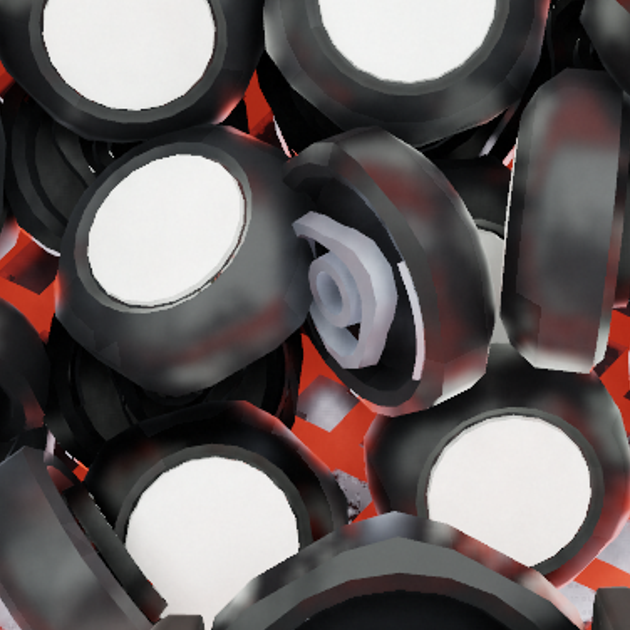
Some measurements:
- Where along the depth axis is the surface at x=588, y=543, counting from the camera?
- 16.2 centimetres
- Is the surface at x=580, y=466 less than 40 centimetres away from where the picture was taken? True or false?
- true
- How far does the surface at x=74, y=528 sit from the surface at x=588, y=543?
- 5.7 centimetres
- Find the distance between the surface at x=223, y=429 and the camera.
- 15.6 centimetres
